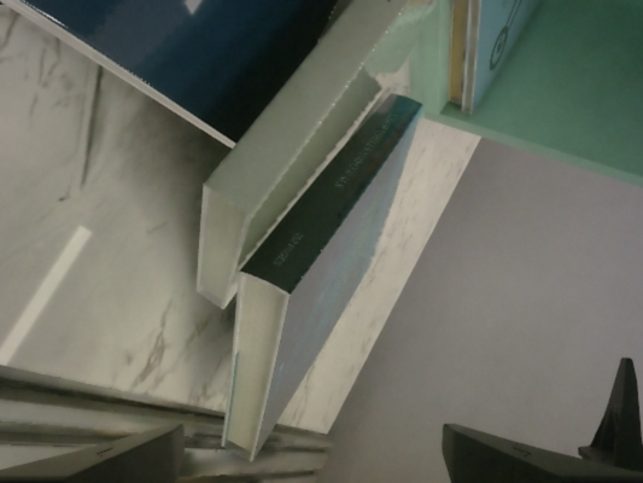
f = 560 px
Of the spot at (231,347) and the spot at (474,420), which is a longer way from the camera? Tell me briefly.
Looks like the spot at (474,420).

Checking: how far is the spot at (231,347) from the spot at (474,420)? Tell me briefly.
Somewhere around 44.5 cm.

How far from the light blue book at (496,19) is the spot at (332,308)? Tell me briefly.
Looks like 25.1 cm.

